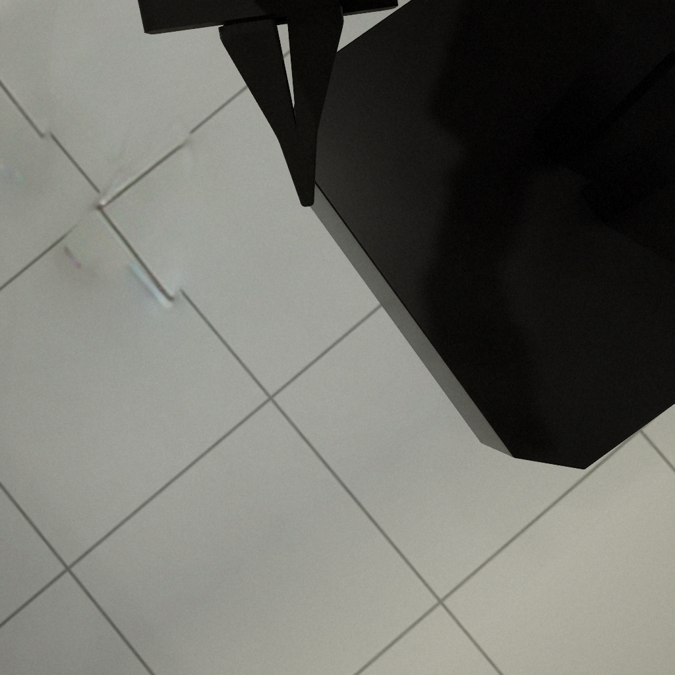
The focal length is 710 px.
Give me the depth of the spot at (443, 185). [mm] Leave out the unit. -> 895
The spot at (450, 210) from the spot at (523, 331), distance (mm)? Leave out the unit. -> 175
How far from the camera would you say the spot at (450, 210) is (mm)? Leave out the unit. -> 893
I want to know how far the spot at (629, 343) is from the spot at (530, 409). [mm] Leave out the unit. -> 147
